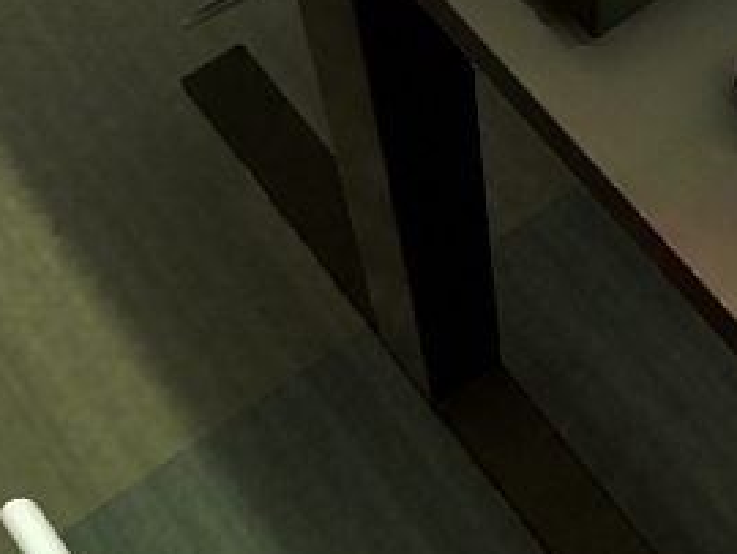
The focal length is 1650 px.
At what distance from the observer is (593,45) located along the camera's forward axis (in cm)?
61.3

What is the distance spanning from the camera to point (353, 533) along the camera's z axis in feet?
4.65

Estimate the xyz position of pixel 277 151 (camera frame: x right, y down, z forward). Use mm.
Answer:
(-81, -112, 1479)

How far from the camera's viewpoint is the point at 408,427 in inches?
57.31

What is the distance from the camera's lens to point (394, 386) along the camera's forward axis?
4.837 ft

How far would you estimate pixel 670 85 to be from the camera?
0.60 meters

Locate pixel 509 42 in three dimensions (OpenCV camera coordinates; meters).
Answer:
(0.053, -0.088, 0.617)

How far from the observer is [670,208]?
57.9cm

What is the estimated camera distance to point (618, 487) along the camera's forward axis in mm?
1410

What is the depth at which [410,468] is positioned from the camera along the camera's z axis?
4.719 feet

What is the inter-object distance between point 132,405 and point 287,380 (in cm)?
14.2

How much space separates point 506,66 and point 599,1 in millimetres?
44

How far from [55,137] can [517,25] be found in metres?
1.08

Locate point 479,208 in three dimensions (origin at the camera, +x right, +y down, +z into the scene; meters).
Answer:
(0.075, -0.046, 1.120)

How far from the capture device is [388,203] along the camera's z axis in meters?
1.05
